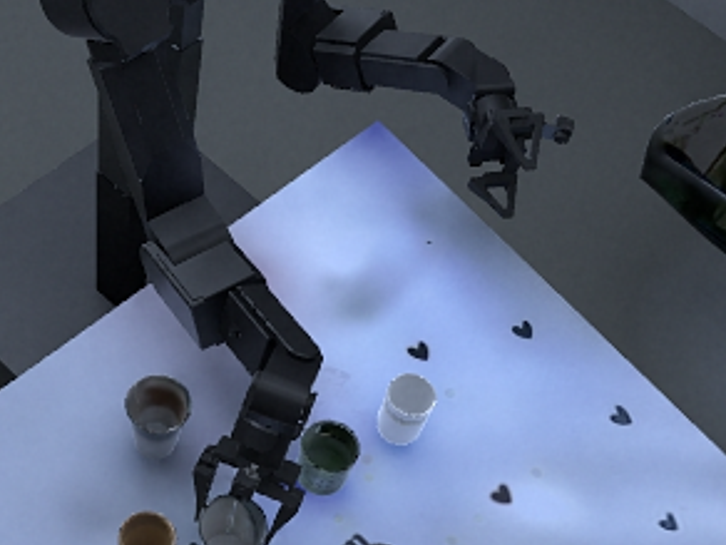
| more distant of the point at (x=448, y=83) / the silver metal tumbler at (x=242, y=533) | the point at (x=448, y=83) |
| the tan cylindrical cup at (x=140, y=531) observed depth | 1.54 m |
| estimated 3D distance, the tan cylindrical cup at (x=140, y=531) to the white cup at (x=408, y=396) | 0.41 m |
| depth reading for the white cup at (x=408, y=396) | 1.74 m |
| measured distance the point at (x=361, y=83) to the point at (x=448, y=83) | 0.16 m |
| camera depth of the point at (x=118, y=185) | 2.09 m |
| 3D dist the green cup at (x=334, y=446) to the silver metal tumbler at (x=242, y=533) | 0.19 m |
| camera-nearest of the point at (x=108, y=297) and the point at (x=137, y=521) | the point at (x=137, y=521) |
